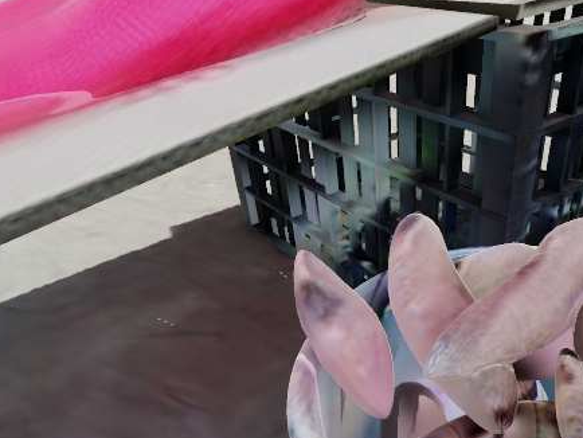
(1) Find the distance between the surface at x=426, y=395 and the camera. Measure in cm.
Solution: 25.1 centimeters
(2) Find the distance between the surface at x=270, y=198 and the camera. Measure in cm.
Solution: 70.3 centimeters
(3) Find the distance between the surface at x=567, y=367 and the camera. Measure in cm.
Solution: 16.0 centimeters
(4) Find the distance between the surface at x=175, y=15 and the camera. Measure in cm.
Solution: 30.7 centimeters
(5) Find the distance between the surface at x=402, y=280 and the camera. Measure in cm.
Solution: 21.6 centimeters
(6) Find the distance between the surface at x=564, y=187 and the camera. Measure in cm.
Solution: 38.0 centimeters
